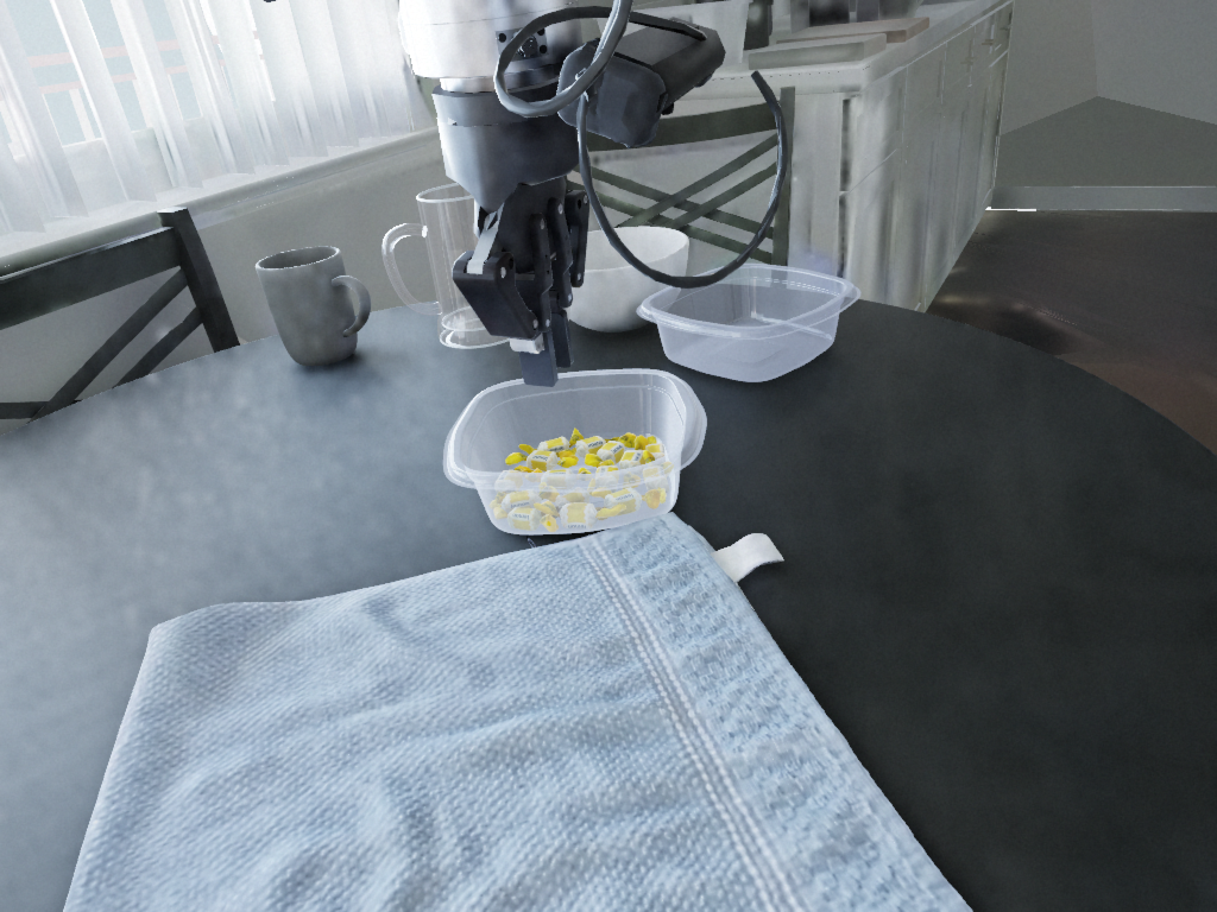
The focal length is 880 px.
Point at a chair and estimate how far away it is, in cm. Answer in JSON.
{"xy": [196, 272], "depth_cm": 107.7}
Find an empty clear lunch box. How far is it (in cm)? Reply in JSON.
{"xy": [708, 335], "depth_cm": 73.7}
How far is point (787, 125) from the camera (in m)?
1.489
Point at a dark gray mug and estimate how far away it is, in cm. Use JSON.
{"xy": [311, 318], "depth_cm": 90.0}
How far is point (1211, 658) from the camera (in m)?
0.423
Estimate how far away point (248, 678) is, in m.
0.480
